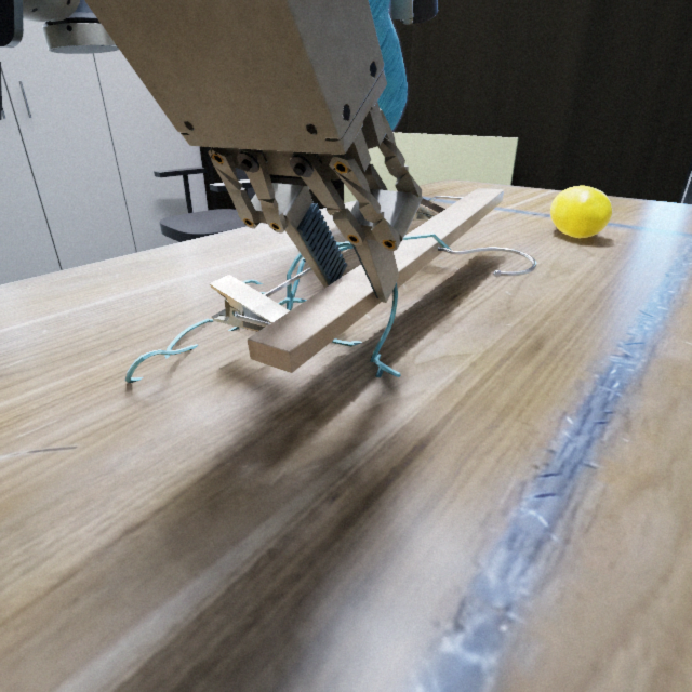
Say whether the yellow lemon seen at (590, 209) sits closer to the lens than the wooden hanger bar seen at (305, 322) does. Format: JSON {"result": false}
How far is the surface at (367, 395) from where the picture was taken, in inches? Format: JSON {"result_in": 10.3}
Measure how far the wooden hanger bar seen at (305, 322) and the yellow lemon seen at (590, 209) are from each other. (in inches) Format: JSON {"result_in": 16.7}
Determine the distance from the surface at (690, 436) to the surface at (689, 662). (in inches) Format: JSON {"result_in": 4.9}
Report the depth value at the loose yarn seen at (143, 358). (in inches) Format: JSON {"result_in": 9.9}
Where along the depth axis is the surface at (614, 454), counting from the camera, in inches? Format: JSON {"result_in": 8.6}
Give me the range from the camera to the surface at (353, 403). (in inches) Format: JSON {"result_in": 10.0}
